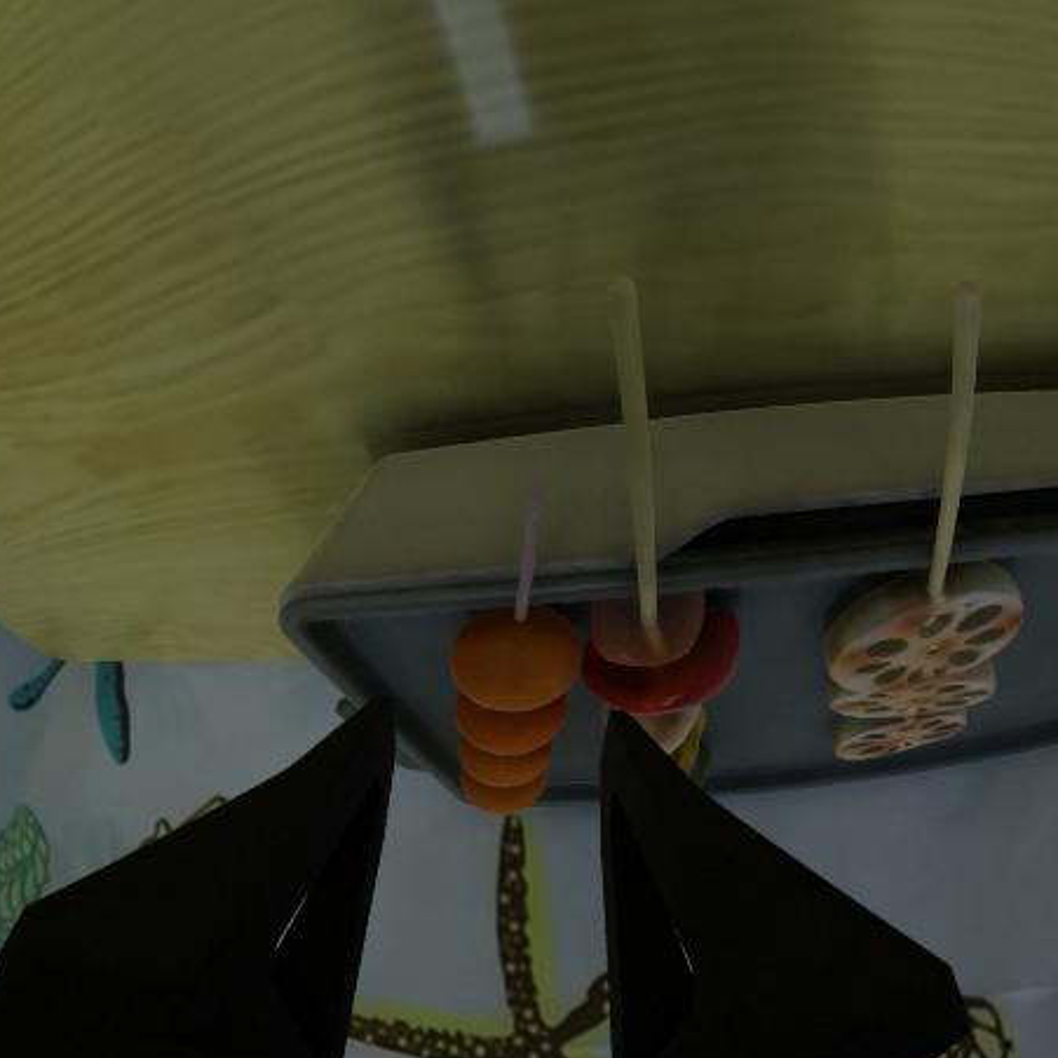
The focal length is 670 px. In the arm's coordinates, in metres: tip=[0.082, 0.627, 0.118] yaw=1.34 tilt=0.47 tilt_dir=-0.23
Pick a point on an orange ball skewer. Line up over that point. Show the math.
Orange ball skewer: at (500, 662)
Spot straight below the gripper: (521, 342)
Error right in the image ≈ -0.001 m
Error up in the image ≈ -0.020 m
Image right, in the arm's axes = (cos(yaw), sin(yaw)) = (cos(1.34), sin(1.34)) = (0.229, 0.973)
Image up, in the arm's axes = (-sin(yaw), cos(yaw)) = (-0.973, 0.229)
Move = error right × image right + error up × image up = -0.001 × (0.229, 0.973) + (-0.020) × (-0.973, 0.229) = (0.019, -0.006) m
Target = tip + move = (0.082, 0.627) + (0.019, -0.006) = (0.101, 0.621) m
Length of the move = √(0.019² + (-0.006)²) = 0.01992 m
Lined up before the move (within 0.02 m)? 0.01992 < 0.02, so yes
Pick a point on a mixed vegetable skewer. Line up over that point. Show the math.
Mixed vegetable skewer: at (650, 653)
Spot straight below the gripper: (521, 342)
Error right in the image ≈ 0.032 m
Error up in the image ≈ -0.016 m
Image right, in the arm's axes = (cos(yaw), sin(yaw)) = (cos(1.34), sin(1.34)) = (0.229, 0.973)
Image up, in the arm's axes = (-sin(yaw), cos(yaw)) = (-0.973, 0.229)
Move = error right × image right + error up × image up = 0.032 × (0.229, 0.973) + (-0.016) × (-0.973, 0.229) = (0.023, 0.027) m
Target = tip + move = (0.082, 0.627) + (0.023, 0.027) = (0.105, 0.654) m
Length of the move = √(0.023² + 0.027²) = 0.035 m
Lined up before the move (within 0.02 m)? 0.035 ≥ 0.02, so no
